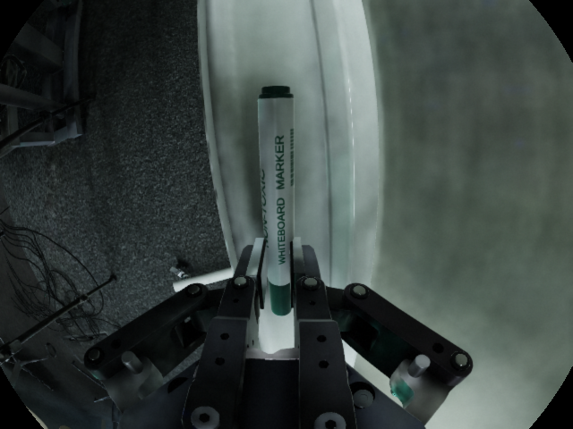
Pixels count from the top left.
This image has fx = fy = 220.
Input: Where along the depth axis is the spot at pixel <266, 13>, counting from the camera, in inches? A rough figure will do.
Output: about 4 in
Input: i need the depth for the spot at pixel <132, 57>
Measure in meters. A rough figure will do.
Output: about 0.49 m
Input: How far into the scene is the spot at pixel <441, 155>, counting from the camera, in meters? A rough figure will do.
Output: about 0.32 m
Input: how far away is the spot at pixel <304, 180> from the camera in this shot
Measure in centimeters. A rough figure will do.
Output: about 14 cm
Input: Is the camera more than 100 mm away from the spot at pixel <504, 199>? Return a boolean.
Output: true
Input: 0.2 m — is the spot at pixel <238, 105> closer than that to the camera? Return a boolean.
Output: true
